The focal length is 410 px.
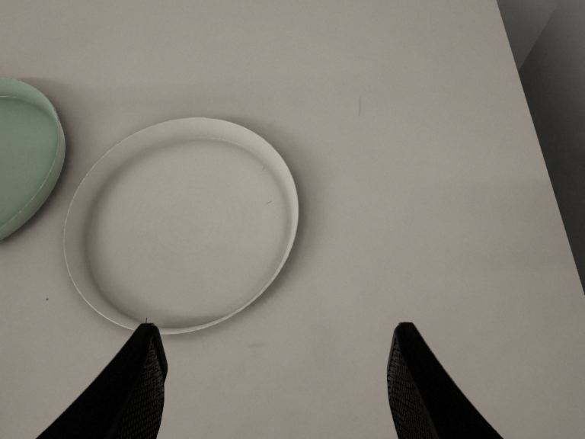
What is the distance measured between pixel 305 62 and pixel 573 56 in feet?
1.169

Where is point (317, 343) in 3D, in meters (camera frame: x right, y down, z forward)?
(0.018, 0.089, 0.297)

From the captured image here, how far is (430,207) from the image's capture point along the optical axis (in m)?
0.335

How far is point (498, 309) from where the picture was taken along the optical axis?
0.298m

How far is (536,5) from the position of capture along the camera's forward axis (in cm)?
54.8

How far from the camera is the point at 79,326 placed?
1.026 feet

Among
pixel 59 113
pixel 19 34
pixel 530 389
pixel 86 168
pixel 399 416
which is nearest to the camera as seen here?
pixel 399 416

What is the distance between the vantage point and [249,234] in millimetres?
333

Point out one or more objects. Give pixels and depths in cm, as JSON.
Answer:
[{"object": "white round dish", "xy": [211, 251], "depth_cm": 32.9}]

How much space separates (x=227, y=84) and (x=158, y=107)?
0.069m

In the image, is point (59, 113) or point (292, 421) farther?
point (59, 113)

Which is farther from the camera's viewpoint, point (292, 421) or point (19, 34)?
point (19, 34)

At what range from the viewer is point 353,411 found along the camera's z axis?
0.277 metres

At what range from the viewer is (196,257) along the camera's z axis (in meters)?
0.327

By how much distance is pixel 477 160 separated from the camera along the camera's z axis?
350 mm

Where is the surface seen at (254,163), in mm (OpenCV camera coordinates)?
(-33, -49, 360)

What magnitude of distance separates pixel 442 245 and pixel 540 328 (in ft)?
0.281

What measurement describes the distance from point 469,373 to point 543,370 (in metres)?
0.049
